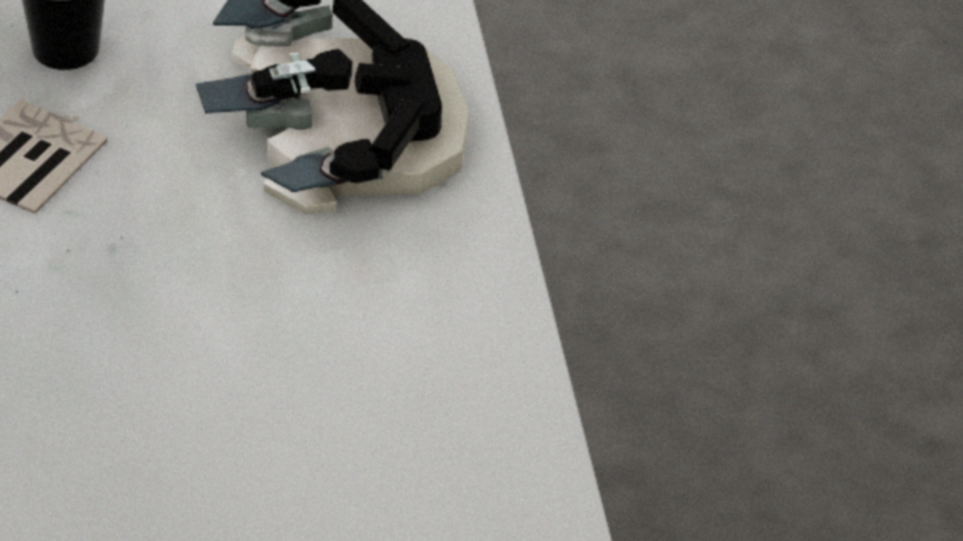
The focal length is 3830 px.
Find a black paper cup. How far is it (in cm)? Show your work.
Pixel: (77, 4)
Edge pixels: (22, 3), (105, 3)
Apparent size = 105 - 22 = 83 px
Real size ≈ 7.6 cm
Depth = focal length * real size / apparent size = 3830 * 7.6 / 83 = 350.7 cm
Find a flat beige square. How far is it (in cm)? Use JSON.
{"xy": [45, 146], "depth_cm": 345.3}
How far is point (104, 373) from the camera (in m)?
3.244
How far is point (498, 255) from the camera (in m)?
3.348
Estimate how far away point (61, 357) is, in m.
3.259
